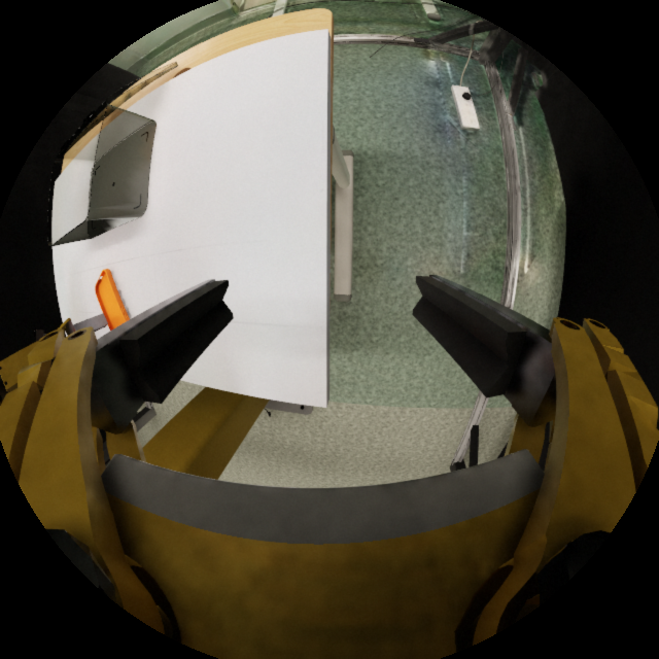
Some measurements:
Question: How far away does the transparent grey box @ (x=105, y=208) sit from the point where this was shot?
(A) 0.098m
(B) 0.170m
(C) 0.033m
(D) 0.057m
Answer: B

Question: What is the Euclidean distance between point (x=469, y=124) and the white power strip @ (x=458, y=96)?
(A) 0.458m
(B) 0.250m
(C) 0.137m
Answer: C

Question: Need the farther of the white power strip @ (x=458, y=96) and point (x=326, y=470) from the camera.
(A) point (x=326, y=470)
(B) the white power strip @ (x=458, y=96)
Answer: A

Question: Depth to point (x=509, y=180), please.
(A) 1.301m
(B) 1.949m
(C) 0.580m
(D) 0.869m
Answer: C

